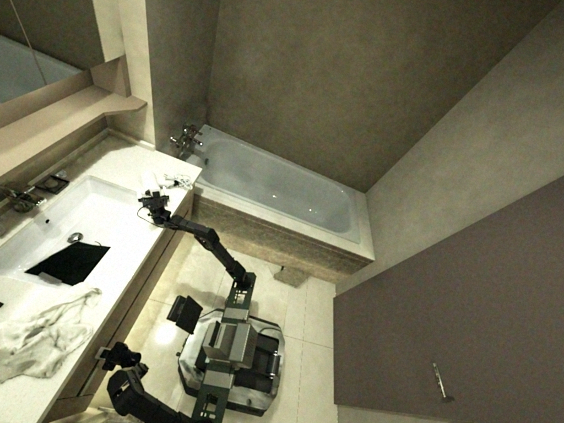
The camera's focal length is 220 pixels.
- The white towel at 38,358 is less than 30 cm from camera, true? Answer yes or no.
- No.
- How far off is point 282,202 from whoever took this picture? No need to be exact.
- 234 cm.
- The white hair dryer at 148,177: less than 300 cm from camera? Answer yes or no.
- Yes.
- Can you tell how far the black square soap dish at 57,189 is from the camera? No need to be exact.
- 94 cm.
